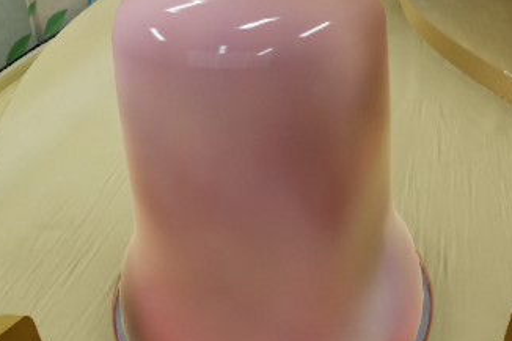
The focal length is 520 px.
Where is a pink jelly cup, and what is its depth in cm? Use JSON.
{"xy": [283, 267], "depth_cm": 9.1}
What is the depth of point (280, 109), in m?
0.076
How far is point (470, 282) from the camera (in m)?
0.154
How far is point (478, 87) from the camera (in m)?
0.261
